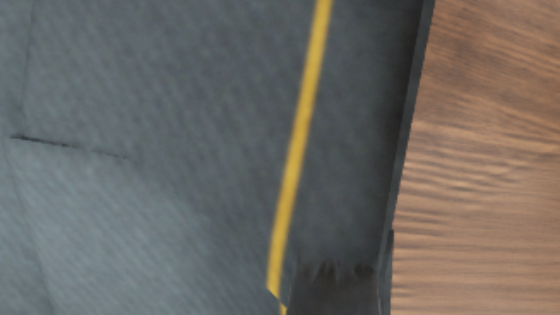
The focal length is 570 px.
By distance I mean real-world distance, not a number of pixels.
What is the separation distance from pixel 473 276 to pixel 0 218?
0.213 metres

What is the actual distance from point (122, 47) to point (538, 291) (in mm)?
263

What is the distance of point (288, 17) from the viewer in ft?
0.293

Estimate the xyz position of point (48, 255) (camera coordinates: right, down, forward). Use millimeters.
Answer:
(-49, 21, 126)

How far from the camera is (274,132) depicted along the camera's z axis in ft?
0.290

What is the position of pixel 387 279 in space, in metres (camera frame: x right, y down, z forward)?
(0.016, 0.018, 0.081)

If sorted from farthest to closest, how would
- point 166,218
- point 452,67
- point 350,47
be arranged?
point 452,67 > point 166,218 > point 350,47

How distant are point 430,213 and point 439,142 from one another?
34mm

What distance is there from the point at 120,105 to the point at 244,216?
3.4 centimetres

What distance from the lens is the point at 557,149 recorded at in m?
0.245

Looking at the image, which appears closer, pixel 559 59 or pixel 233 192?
pixel 233 192

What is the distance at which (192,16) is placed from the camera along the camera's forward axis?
0.322 feet

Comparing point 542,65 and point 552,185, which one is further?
point 552,185

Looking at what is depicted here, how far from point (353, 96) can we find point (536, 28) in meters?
0.161

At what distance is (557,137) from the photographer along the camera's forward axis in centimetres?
24.2

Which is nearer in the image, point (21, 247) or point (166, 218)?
point (166, 218)

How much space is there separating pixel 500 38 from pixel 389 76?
5.87 inches

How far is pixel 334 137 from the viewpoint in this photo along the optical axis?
8.4cm

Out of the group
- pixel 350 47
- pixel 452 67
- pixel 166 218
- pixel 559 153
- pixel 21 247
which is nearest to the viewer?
pixel 350 47

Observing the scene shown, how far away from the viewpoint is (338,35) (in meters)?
0.085

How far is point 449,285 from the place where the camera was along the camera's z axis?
26.9 cm

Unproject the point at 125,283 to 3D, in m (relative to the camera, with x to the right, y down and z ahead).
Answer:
(-0.031, 0.026, 0.119)

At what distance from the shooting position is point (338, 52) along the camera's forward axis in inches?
3.36
